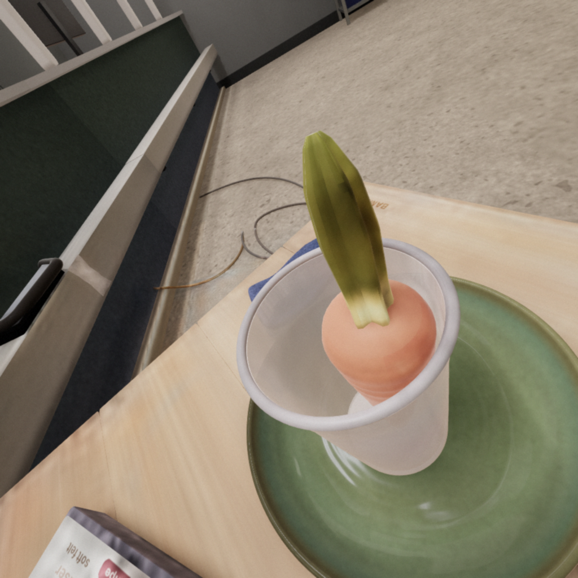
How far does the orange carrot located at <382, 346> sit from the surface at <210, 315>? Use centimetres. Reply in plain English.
I get 31.8 centimeters.
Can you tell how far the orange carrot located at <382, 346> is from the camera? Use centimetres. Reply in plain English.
Its depth is about 10.8 centimeters.
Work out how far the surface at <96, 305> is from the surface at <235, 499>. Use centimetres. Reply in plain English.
Best guess: 74.4 centimeters.
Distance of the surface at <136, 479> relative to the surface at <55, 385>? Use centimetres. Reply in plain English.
Estimated: 49.8 centimeters.
